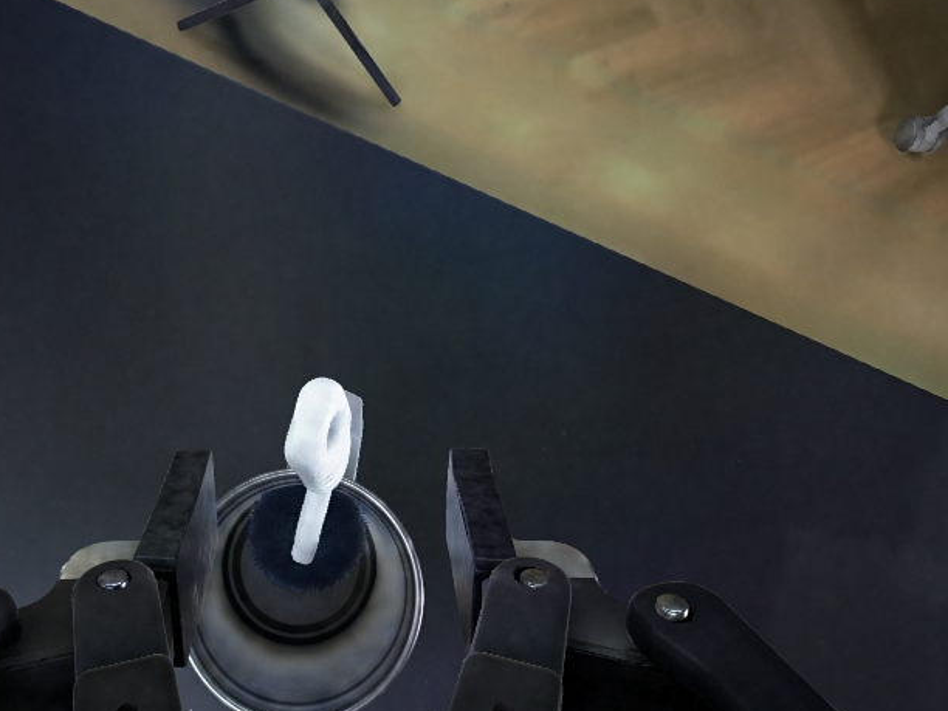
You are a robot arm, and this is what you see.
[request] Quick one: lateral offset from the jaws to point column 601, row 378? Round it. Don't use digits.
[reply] right six inches
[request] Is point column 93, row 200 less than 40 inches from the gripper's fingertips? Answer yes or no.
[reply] yes
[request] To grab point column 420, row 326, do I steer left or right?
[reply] right
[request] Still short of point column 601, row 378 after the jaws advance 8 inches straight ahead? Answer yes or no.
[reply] yes
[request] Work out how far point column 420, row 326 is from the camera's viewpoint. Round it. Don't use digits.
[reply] twenty-one inches
